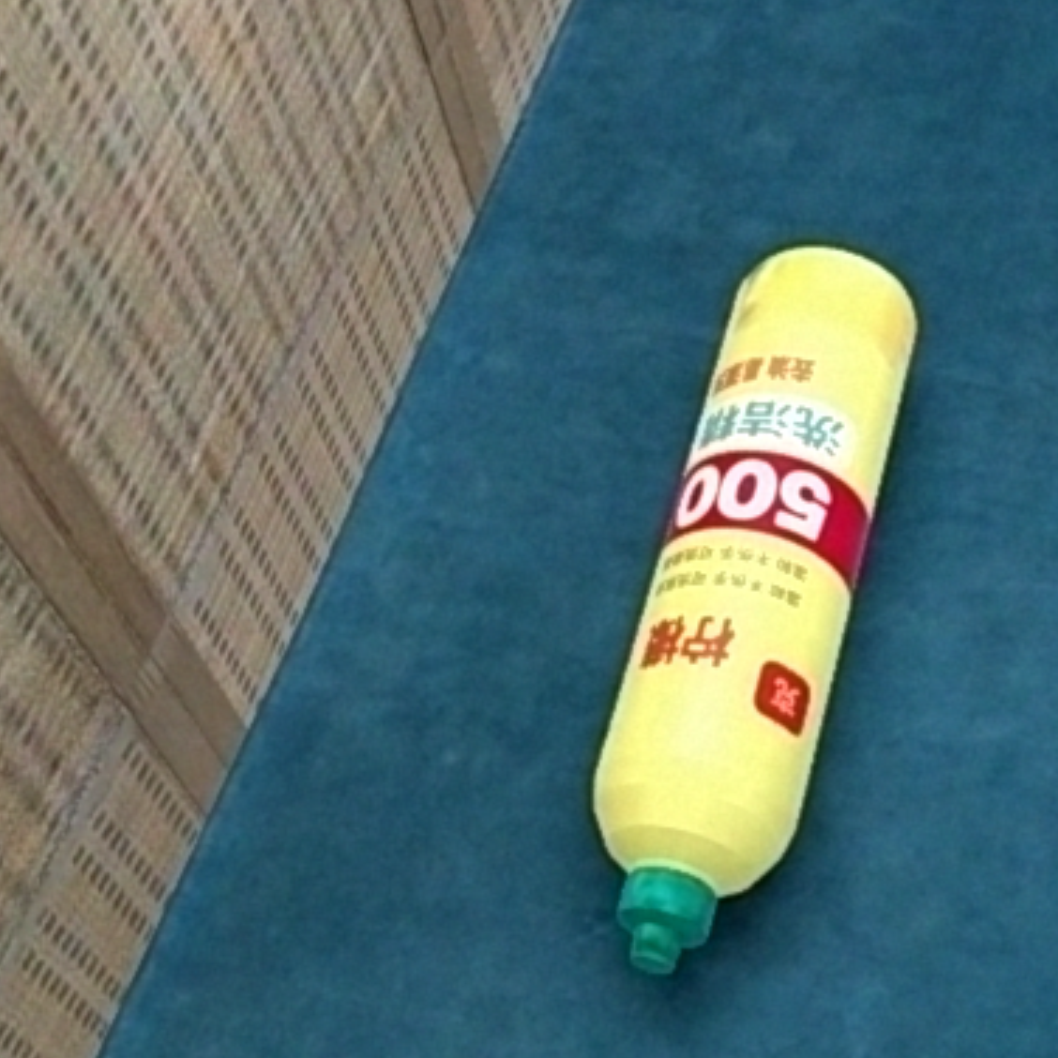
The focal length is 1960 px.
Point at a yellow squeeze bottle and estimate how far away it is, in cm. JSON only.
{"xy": [780, 600], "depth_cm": 55.9}
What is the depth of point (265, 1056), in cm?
58.2
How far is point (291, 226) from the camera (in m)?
1.18
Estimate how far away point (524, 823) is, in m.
0.60
